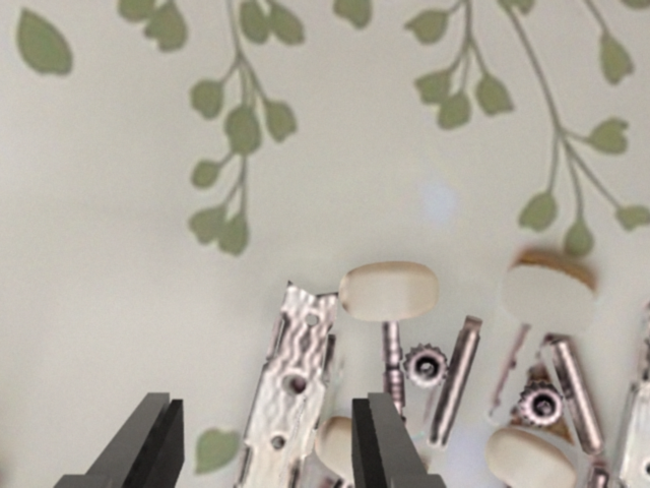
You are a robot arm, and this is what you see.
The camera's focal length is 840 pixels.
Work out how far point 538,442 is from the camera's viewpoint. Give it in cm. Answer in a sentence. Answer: From where the picture was taken, point 538,442 is about 20.5cm away.
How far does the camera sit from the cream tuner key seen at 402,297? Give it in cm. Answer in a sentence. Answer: The cream tuner key seen at 402,297 has a depth from the camera of 19.6cm.
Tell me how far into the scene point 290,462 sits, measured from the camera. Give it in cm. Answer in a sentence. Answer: From where the picture was taken, point 290,462 is about 20.5cm away.
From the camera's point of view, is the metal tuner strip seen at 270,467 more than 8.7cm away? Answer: Yes
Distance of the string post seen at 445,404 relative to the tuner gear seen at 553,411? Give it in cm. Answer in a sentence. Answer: A string stretched from the tuner gear seen at 553,411 to the string post seen at 445,404 would measure 2.6cm.
